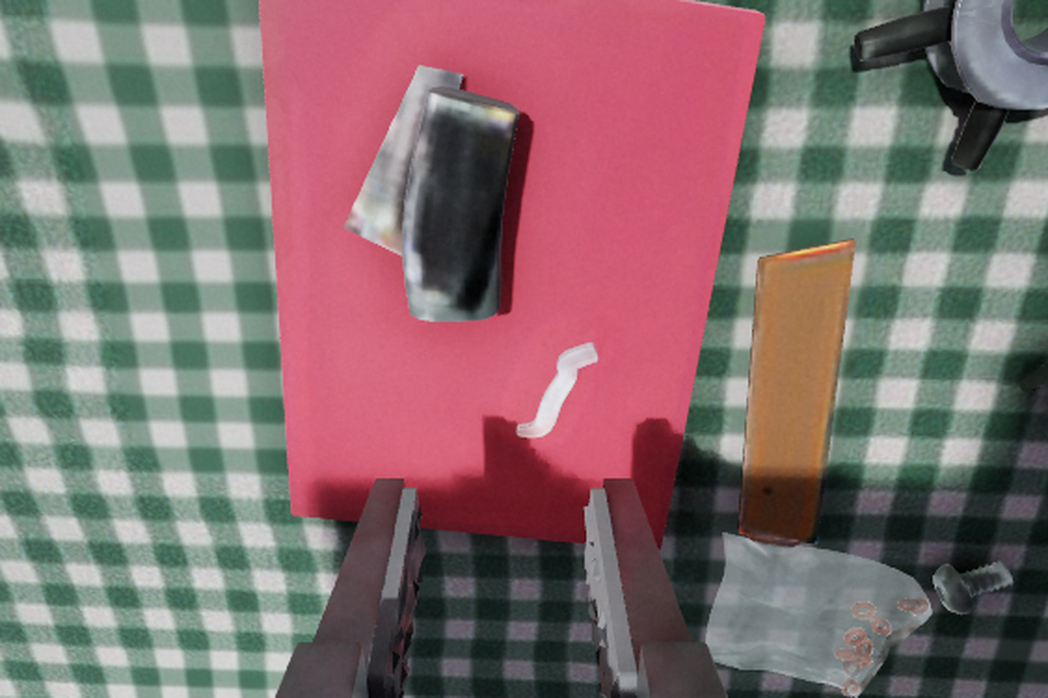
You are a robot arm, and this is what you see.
What's the biggest dimension of the small black block, in inches?

1.8 inches

With the gripper opened to 0.8 inches, will the small clear plastic bag fit between the fingers? True or false?

false

Give your best guess for how wide the orange strip is. (in inches)

0.8 inches

what is distance between the small black block @ <445, 147> and the silver screw @ <965, 589>
(in inches)

6.2 inches

